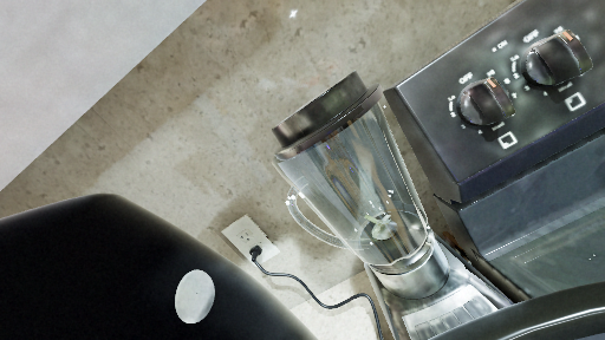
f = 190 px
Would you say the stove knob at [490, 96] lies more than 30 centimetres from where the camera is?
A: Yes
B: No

B

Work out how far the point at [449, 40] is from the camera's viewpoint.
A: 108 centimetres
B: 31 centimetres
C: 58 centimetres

B

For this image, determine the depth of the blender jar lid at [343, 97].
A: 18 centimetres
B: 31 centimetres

A

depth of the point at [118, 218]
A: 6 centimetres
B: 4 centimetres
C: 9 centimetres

C

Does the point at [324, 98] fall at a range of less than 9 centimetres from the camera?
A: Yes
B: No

B

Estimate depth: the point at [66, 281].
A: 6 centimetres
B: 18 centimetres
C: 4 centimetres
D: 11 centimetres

A

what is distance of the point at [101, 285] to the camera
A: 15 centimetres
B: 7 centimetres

B

